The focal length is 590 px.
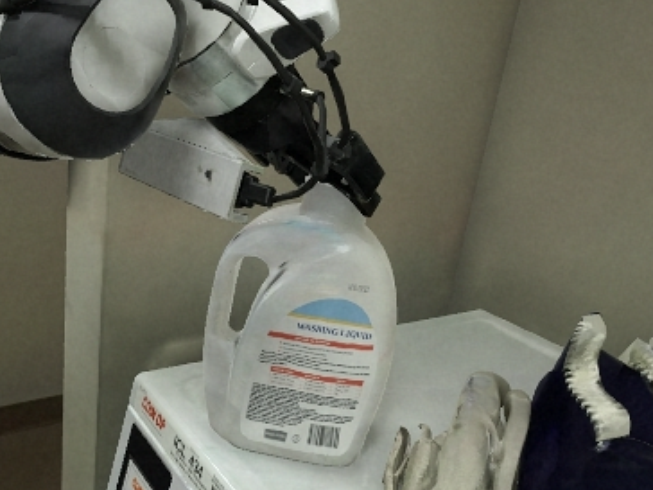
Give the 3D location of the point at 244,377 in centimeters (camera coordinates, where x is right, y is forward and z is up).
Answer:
(-7.7, 55.4, -12.6)

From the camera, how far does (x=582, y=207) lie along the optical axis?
1.03 metres

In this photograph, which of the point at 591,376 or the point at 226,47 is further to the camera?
the point at 591,376

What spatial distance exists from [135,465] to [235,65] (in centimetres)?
47.7

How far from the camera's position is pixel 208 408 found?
23.42 inches

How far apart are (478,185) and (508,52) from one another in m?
0.25

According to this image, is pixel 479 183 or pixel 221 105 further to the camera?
pixel 479 183

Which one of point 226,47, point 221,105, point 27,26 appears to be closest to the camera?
point 27,26

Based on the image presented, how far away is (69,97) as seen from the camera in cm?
28.3

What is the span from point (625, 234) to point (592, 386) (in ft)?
1.89

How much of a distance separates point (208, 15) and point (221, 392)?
36.8cm

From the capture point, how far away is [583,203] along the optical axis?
1.03 m

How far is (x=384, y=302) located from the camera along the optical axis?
533 mm

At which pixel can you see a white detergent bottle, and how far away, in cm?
[273,386], 55.0 cm

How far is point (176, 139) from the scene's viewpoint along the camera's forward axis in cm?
40.8

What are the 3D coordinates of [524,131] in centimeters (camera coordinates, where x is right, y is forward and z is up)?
(37.0, 110.2, 20.9)

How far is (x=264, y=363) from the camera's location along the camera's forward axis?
21.48 inches

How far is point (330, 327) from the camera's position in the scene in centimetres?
53.2
